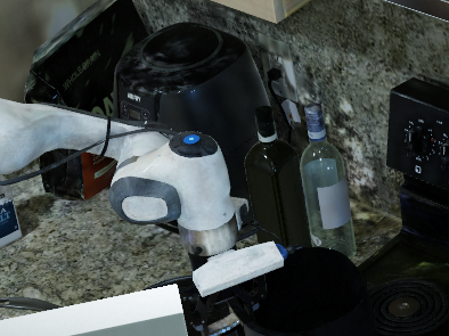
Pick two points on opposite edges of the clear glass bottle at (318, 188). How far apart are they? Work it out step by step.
True size ≈ 7.7 cm
Edges: (303, 191), (347, 185)
Size in the image = √((347 - 303)² + (191 - 185)²) = 44 px
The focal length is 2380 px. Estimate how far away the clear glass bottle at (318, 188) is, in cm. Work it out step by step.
Depth = focal length · true size / size in the image = 2380 · 7.7 / 44 = 416.5 cm
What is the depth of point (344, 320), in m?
3.598
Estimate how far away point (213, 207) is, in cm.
350.3
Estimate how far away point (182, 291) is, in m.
3.603
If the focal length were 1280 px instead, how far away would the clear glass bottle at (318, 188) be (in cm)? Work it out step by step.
Depth = focal length · true size / size in the image = 1280 · 7.7 / 44 = 224.0 cm
